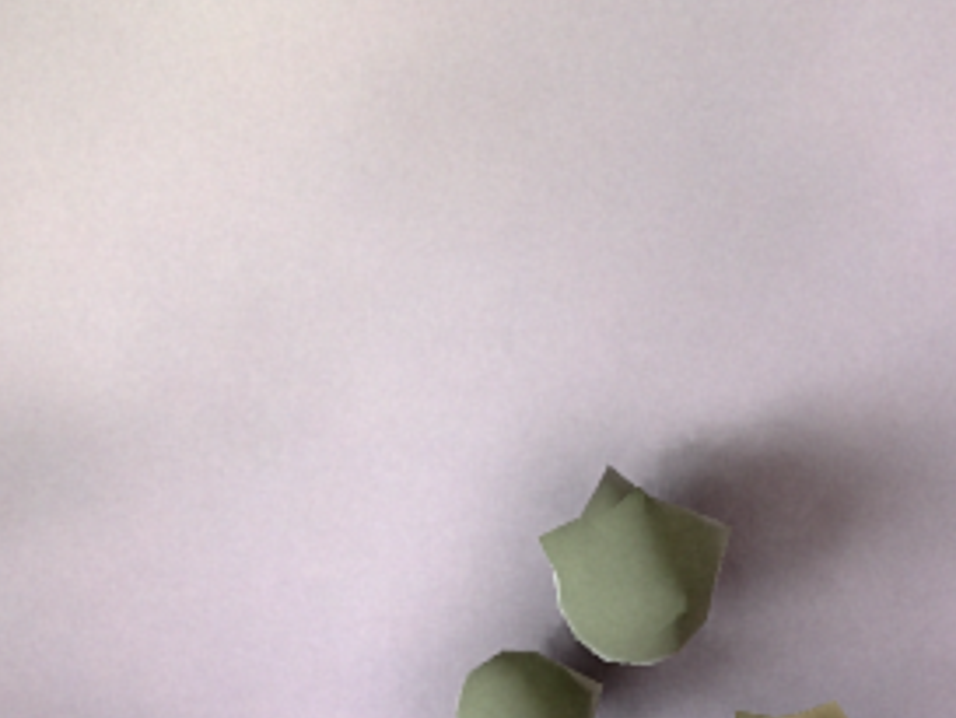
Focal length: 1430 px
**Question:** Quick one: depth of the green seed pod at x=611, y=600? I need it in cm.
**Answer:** 10.5

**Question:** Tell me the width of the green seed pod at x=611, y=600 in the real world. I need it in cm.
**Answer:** 1.3

